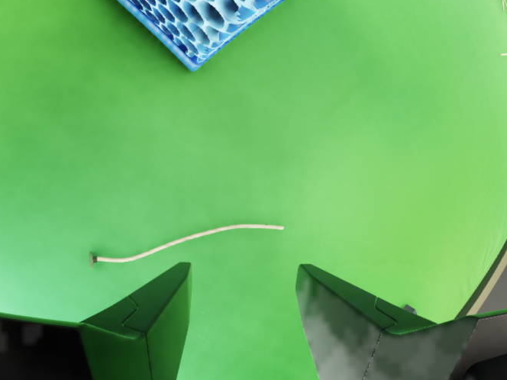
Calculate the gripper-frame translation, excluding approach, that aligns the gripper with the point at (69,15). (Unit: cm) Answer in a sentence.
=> Aligning the claw with the point at (69,15) in the tool frame takes 9.2 cm to the left and 11.8 cm up.
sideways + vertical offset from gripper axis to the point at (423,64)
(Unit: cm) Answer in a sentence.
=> Centering the claw on the point at (423,64) means moving it 17.0 cm to the right and 11.7 cm up.
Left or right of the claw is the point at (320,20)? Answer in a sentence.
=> To center on the point at (320,20), the arm must translate right.
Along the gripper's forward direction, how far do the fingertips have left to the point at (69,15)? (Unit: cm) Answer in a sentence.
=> Projected onto the approach axis, the distance from the fingertips to the point at (69,15) comes to 7.4 cm.
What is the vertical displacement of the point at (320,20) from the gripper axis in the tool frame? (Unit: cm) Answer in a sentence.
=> Looking through the wrist camera, the vertical separation between the gripper's forward line and the point at (320,20) is 12.7 cm up.
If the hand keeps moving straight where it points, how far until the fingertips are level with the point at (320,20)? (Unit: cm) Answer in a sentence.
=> In the gripper's forward direction, the gap from the tips to the point at (320,20) measures 12.0 cm.
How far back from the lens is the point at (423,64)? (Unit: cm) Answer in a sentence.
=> The point at (423,64) lies at roughly 20.4 cm from the camera.
